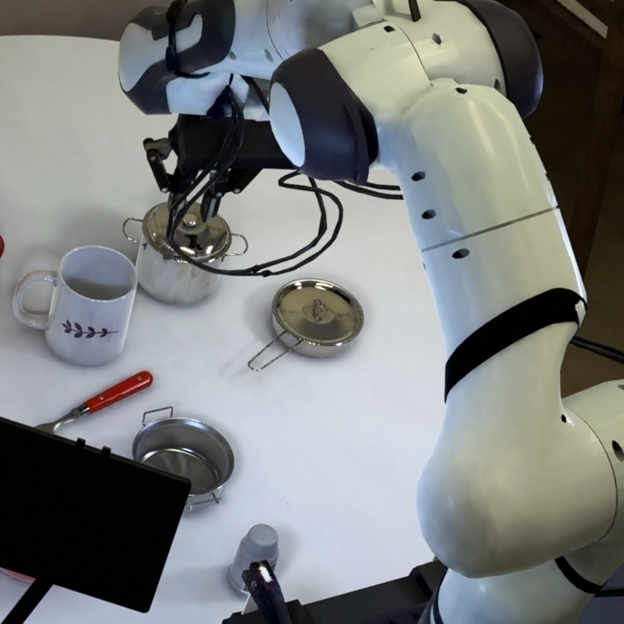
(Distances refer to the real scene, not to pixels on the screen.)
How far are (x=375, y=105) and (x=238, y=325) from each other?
2.540 feet

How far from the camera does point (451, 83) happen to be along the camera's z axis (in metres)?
1.830

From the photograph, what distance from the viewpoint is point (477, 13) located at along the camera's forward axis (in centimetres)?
187.5

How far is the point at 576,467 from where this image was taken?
1754 mm

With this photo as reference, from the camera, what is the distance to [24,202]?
2.628 metres

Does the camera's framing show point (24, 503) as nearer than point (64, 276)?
Yes

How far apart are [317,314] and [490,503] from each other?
0.861 m

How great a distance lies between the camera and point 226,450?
2.385 m

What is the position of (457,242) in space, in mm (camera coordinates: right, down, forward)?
(107, -51, 1766)

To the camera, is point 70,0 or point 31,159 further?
point 70,0

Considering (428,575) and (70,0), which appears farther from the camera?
(70,0)

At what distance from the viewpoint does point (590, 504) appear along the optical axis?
5.776ft

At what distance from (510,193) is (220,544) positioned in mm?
702

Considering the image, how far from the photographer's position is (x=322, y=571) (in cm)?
234.9

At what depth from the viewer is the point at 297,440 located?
246.4 centimetres

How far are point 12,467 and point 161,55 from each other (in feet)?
2.081

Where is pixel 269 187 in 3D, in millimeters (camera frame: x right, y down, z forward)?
(-48, -141, 2729)
